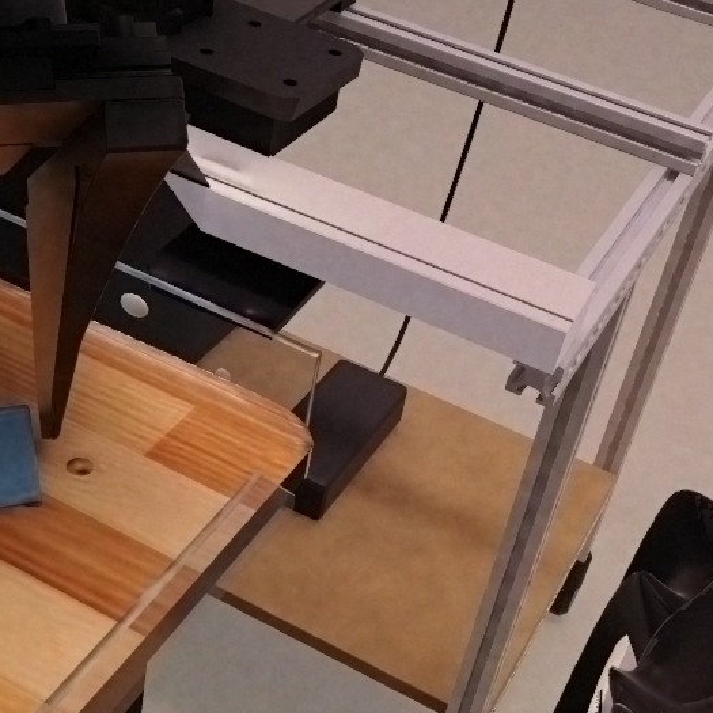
Which of the spot at 287,588 and the spot at 504,444 is at the greater distance from the camera? The spot at 504,444
How far is the spot at 454,605 from where the picture was taken? 0.889 meters
In this picture, how far from the camera is the spot at 15,175? 0.797 meters
Relative to the camera, is the spot at 534,515 farther off than the spot at 433,641? Yes or no? No
Is the spot at 45,571 nearer than 0.7 meters to the camera or not? Yes or no? Yes
Straight-line distance, the spot at 433,641 to the spot at 45,571? 0.530 meters
Estimate, in the real 3D scene, the distance from the spot at 534,515 to the spot at 504,444. 0.333 meters
how far between the spot at 15,175 and the spot at 287,588 0.314 meters
